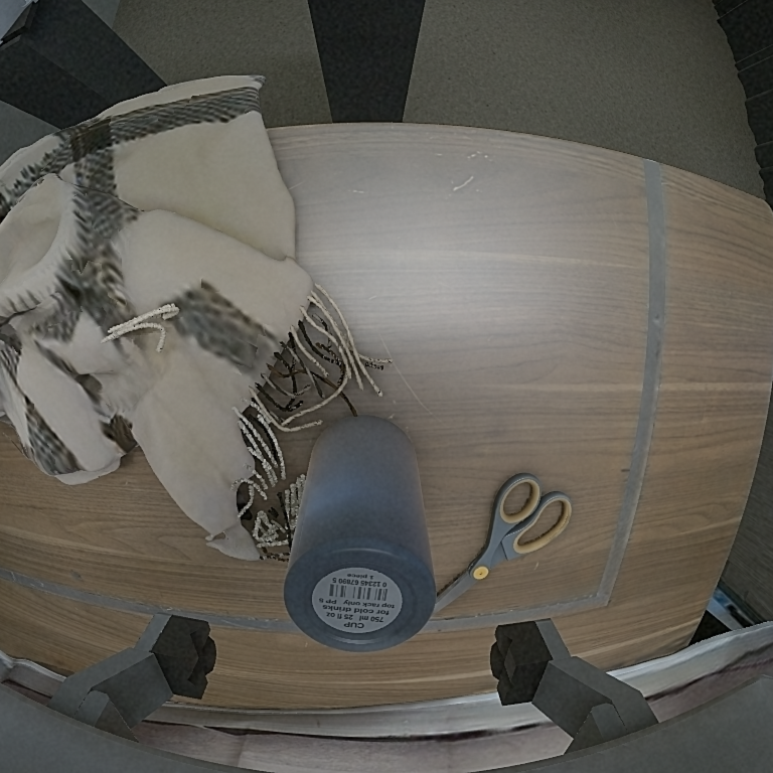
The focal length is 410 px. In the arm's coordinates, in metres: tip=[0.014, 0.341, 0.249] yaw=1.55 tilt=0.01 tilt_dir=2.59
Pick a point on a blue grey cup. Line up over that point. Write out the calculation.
Blue grey cup: pixel (384, 564)
Where the gripper would land: (362, 421)
Offset right in the picture ≈ 0.011 m
Offset up in the picture ≈ -0.019 m
Picture right, in the arm's axes = (cos(yaw), sin(yaw)) = (cos(1.55), sin(1.55)) = (0.021, 1.000)
Picture up, in the arm's axes = (-sin(yaw), cos(yaw)) = (-1.000, 0.021)
Move = offset right × picture right + offset up × picture up = 0.011 × (0.021, 1.000) + (-0.019) × (-1.000, 0.021) = (0.019, 0.011) m
Goal = tip + move = (0.014, 0.341) + (0.019, 0.011) = (0.033, 0.352) m
Distance to move = √(0.019² + 0.011²) = 0.022 m
Lined up to begin with (within 0.02 m)? 0.022 ≥ 0.02, so no
